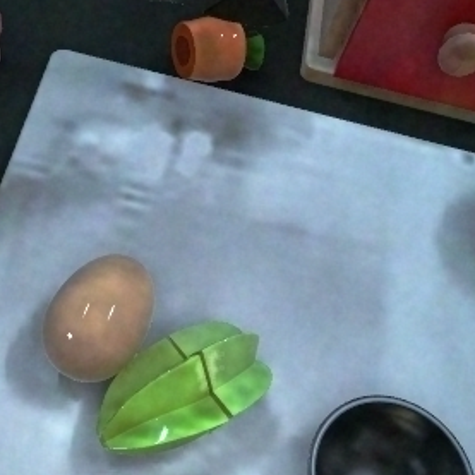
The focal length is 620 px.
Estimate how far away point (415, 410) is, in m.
0.264
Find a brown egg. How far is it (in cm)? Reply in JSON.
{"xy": [98, 319], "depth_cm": 24.4}
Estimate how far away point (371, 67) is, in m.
0.368
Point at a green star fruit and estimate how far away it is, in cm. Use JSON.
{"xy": [163, 417], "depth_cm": 24.5}
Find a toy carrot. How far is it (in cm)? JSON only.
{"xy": [228, 47], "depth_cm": 35.1}
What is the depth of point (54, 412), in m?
0.269
